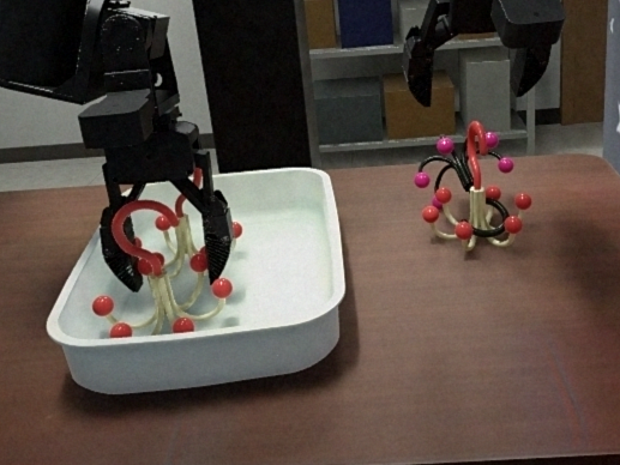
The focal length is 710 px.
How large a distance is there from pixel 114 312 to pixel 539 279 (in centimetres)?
43.2

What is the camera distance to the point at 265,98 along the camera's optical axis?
3.502 feet

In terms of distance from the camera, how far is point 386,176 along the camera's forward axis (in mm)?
1019

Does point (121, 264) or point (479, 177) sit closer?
point (121, 264)

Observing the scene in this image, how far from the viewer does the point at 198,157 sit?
2.263 ft

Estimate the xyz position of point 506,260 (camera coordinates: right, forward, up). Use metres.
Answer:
(0.213, 0.761, -0.030)

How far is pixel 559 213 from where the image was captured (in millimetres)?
849

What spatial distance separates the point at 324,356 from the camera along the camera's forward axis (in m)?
0.62

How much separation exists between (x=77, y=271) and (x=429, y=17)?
0.41 meters

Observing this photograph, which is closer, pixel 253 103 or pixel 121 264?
pixel 121 264

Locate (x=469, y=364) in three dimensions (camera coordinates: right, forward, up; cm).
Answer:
(13.6, 60.9, -11.2)

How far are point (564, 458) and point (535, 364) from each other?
0.343ft

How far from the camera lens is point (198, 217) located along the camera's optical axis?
3.008 ft

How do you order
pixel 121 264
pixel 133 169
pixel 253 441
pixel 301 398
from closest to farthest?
pixel 253 441, pixel 301 398, pixel 133 169, pixel 121 264

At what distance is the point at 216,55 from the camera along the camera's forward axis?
1.04 m

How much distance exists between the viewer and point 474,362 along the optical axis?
2.006 ft

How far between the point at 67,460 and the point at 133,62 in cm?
32.3
